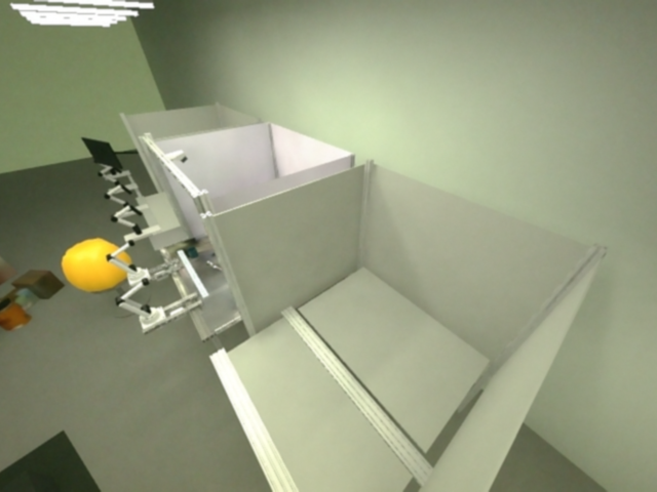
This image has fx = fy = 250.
> Guess how far the spot at pixel x=215, y=328 is from the lens.
About 174 centimeters
> Need depth of the spot at pixel x=222, y=194 from the camera.
About 255 centimeters
> Need the closer of the spot at pixel x=193, y=153 and the spot at pixel x=198, y=328 to the camera.
The spot at pixel x=198, y=328
> Please tell me the depth of the spot at pixel x=163, y=233 as seen from the camera.
About 264 centimeters
> whether the spot at pixel x=327, y=154 is farther from the viewer than the spot at pixel x=232, y=153
Write 1 for yes and 0 for no.
0
> I'd like to know the distance between the spot at pixel x=193, y=153 and the spot at pixel x=163, y=233.
About 97 centimeters
